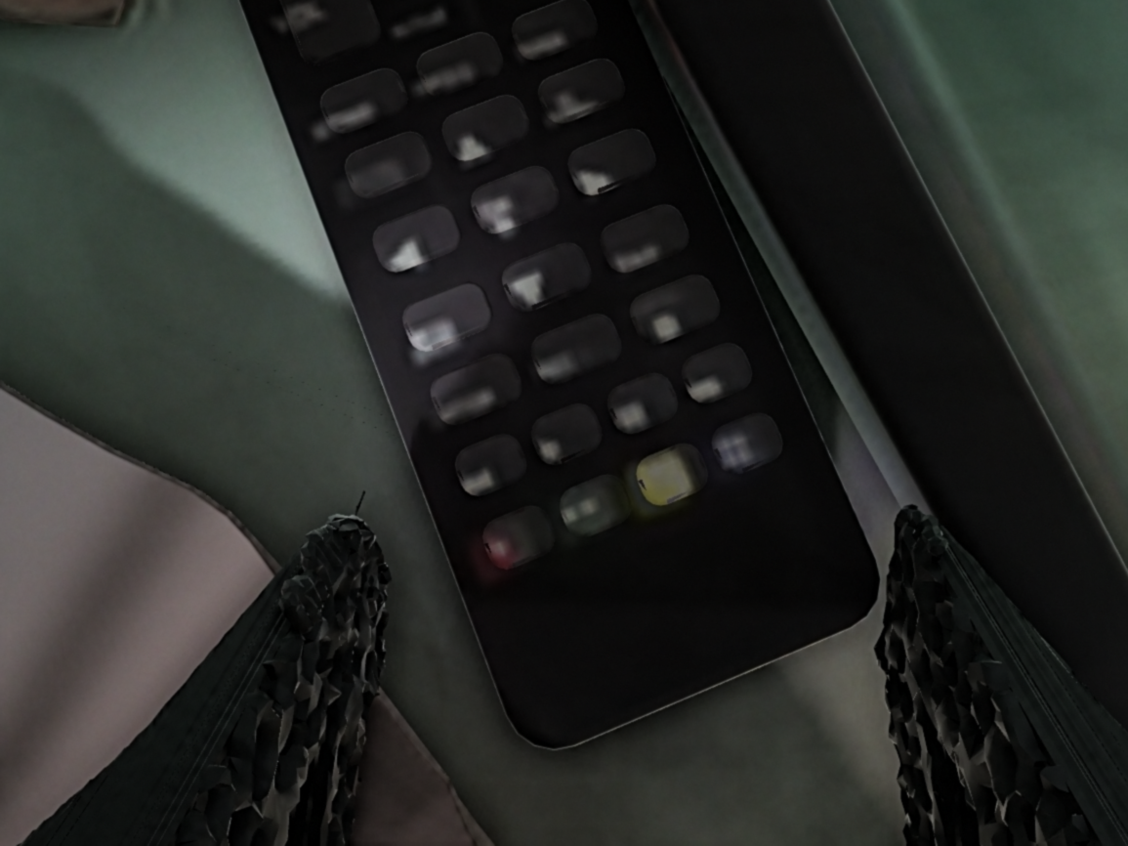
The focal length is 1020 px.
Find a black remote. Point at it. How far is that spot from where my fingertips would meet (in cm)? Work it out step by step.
Where the fingertips would meet: pixel (630, 550), depth ≈ 11.0 cm
Black remote: pixel (682, 486), depth ≈ 11.8 cm
Ahead = object depth - fingertip depth = 11.8 - 11.0 = 0.8 cm
Right of the fingertips ≈ 0.6 cm
Down from the fingertips ≈ -0.6 cm
Total distance = √(ahead² + right² + down²) = √(0.8² + 0.6² + (-0.6)²) = 1.2 cm
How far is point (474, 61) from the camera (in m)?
0.127
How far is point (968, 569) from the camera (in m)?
0.095
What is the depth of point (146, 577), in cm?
10.8
